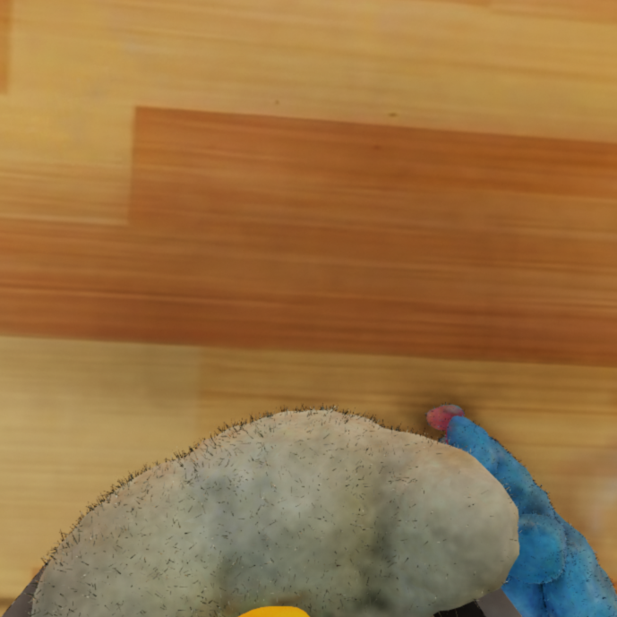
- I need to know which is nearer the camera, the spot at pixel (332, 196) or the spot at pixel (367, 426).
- the spot at pixel (367, 426)
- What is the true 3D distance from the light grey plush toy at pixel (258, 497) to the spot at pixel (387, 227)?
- 10.1 cm
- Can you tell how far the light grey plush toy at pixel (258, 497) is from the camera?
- 6.0 cm
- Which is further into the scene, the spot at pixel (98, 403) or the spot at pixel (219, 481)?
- the spot at pixel (98, 403)
